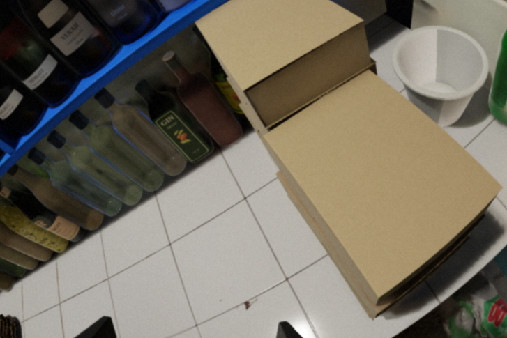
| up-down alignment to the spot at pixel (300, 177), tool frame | down: 2.2 centimeters |
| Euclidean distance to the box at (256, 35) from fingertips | 35.0 centimeters |
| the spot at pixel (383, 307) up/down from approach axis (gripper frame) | down: 13.8 centimeters |
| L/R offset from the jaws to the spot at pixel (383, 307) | right: 17.9 centimeters |
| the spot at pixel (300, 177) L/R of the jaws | right |
